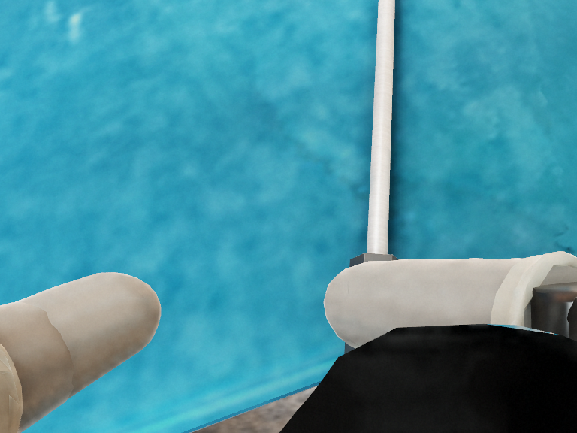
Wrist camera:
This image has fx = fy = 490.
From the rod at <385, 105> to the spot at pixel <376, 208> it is 4.3 centimeters.
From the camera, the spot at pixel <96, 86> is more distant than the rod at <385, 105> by 2.8 centimeters.
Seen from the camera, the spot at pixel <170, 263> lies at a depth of 18.1 centimeters.
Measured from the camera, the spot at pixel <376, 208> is 16.9 centimeters away.
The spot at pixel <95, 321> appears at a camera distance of 8.1 centimeters.
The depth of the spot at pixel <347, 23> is 21.3 centimeters.
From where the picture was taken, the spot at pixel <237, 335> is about 16.9 centimeters away.
